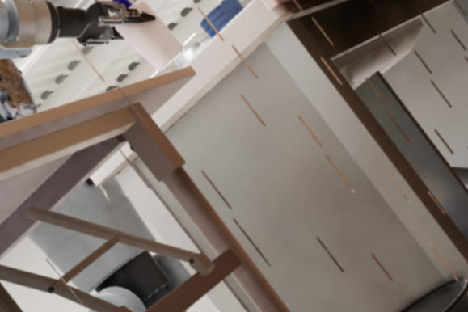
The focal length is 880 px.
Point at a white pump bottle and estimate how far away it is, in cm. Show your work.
Pixel: (153, 48)
Opposite edges: (136, 50), (164, 22)
Apparent size = sqrt((164 - 136)^2 + (50 - 22)^2) = 40 px
Physical size ≈ 7.2 cm
Depth = focal length * physical size / apparent size = 880 * 7.2 / 40 = 158.4 cm
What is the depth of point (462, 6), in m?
2.149
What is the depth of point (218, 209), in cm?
150.3
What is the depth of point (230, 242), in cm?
107.9
